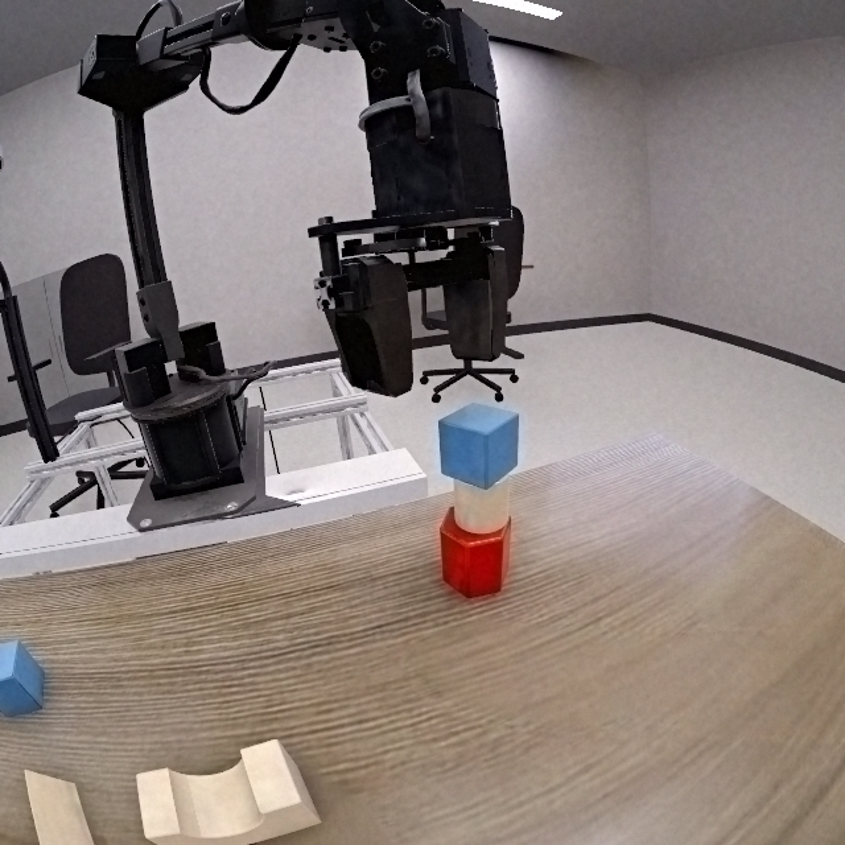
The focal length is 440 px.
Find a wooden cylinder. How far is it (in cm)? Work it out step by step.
Location: (486, 515)
Edges: (454, 504), (508, 502)
Apparent size = √((508 - 454)² + (504 - 502)²) = 54 px
True size ≈ 2.7 cm
Depth = focal length × true size / apparent size = 440 × 2.7 / 54 = 22.0 cm
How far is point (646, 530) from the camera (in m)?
0.26
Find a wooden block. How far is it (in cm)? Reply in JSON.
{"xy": [221, 802], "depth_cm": 10.6}
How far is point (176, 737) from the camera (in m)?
0.14
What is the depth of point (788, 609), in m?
0.17
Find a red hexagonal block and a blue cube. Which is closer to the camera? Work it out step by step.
Red hexagonal block: pixel (473, 572), depth ≈ 21.9 cm
Blue cube: pixel (473, 436), depth ≈ 19.5 cm
Depths: 19.5 < 21.9
Closer: blue cube
